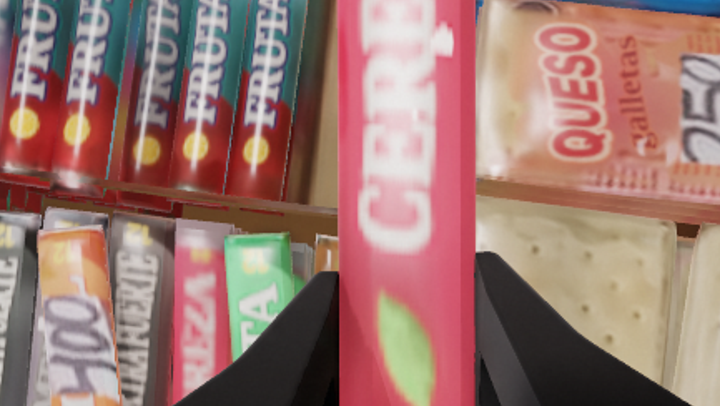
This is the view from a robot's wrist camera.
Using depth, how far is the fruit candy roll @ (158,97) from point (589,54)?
about 13.1 centimeters
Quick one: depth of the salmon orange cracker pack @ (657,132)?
about 26.8 centimeters
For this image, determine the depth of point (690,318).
about 26.9 centimeters
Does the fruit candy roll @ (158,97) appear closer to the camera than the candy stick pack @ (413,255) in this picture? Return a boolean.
false
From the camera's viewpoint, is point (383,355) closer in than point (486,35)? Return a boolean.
true
